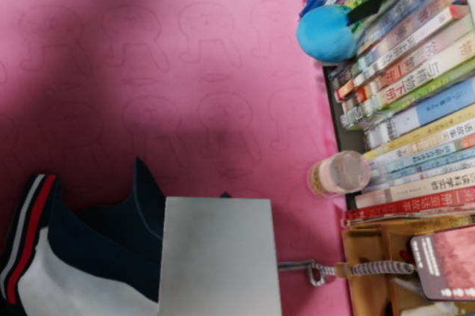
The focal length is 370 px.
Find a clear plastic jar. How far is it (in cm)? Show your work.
Location: (331, 173)
Edge pixels: (310, 189), (368, 162)
Span in pixels = √((368 − 310)² + (189 − 162)²) = 64 px
Actual span ≈ 8.0 cm
Depth = focal length × actual span ÷ span in pixels = 370 × 8.0 ÷ 64 = 46.2 cm
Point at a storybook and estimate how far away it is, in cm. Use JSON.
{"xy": [430, 156], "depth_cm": 40.6}
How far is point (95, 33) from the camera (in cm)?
48.3
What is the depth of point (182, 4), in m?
0.511
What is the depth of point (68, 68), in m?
0.471
